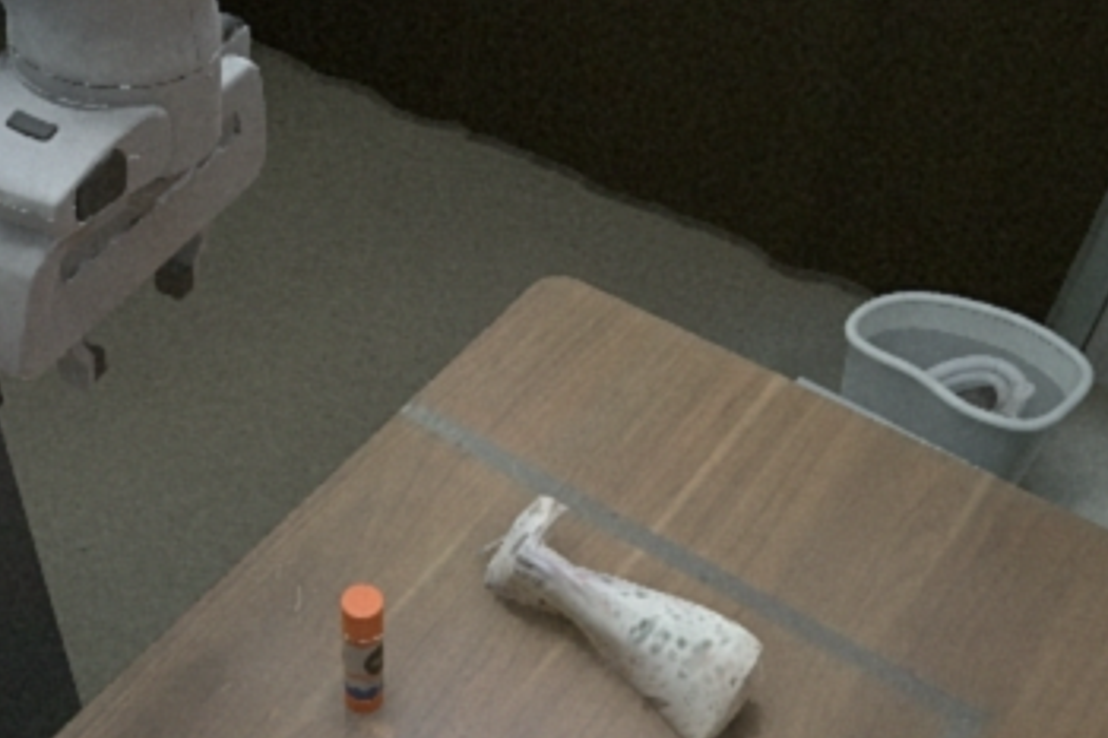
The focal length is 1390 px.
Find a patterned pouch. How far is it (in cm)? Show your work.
Pixel: (672, 635)
Opposite edges: (512, 529), (740, 705)
Span in pixels = √((740 - 512)² + (705 - 529)²) = 288 px
Real span ≈ 18.6 cm
Distance = focal length × real span / span in pixels = 1390 × 18.6 / 288 = 89.8 cm
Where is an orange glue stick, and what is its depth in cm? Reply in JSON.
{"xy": [362, 695], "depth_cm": 87.2}
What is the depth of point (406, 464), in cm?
103.8
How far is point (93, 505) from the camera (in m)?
2.137
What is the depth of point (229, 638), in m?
0.925
